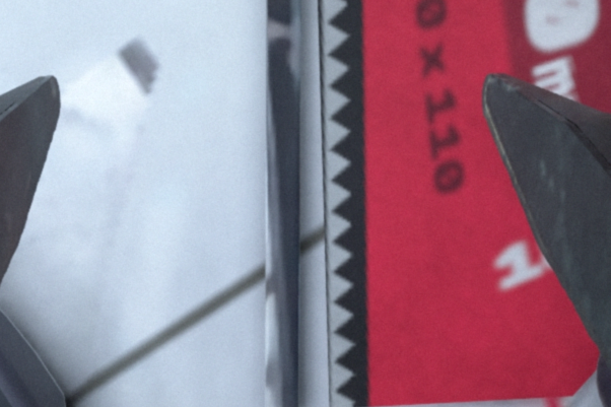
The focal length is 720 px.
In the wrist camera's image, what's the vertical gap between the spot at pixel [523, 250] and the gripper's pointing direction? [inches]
Shift 2.5in down to line up.

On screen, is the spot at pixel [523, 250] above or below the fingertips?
The spot at pixel [523, 250] appears below the fingertips in the image.

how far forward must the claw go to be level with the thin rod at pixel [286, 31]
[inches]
About 2.3in, forward only.

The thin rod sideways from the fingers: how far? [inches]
For the thin rod: 0.3in right.

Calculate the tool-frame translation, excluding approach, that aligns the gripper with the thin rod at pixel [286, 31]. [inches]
Move 0.3in right and 0.5in down.

